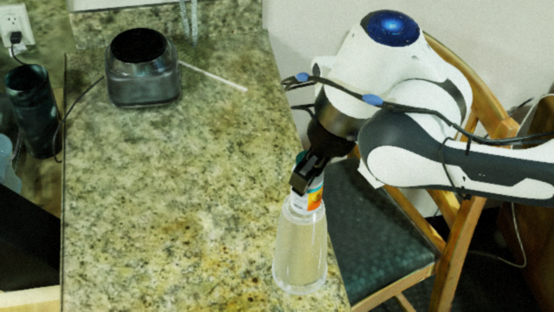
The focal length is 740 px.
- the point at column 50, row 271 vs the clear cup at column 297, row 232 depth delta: 0.18 metres
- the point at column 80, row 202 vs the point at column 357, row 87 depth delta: 0.54 metres
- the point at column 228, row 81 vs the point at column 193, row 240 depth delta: 0.32 metres
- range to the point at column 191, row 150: 1.56 metres
